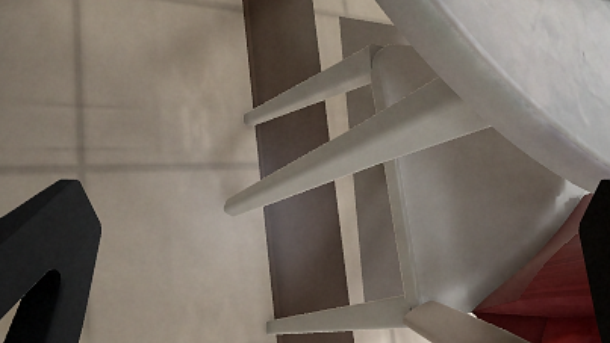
point (70, 200) depth from viewpoint ... 9.1 centimeters
viewer distance to point (418, 316) ... 66.9 centimeters
viewer distance to point (594, 339) ... 59.0 centimeters
point (460, 333) distance from lens ... 62.5 centimeters
line length point (418, 316) to point (70, 200) ... 63.2 centimeters
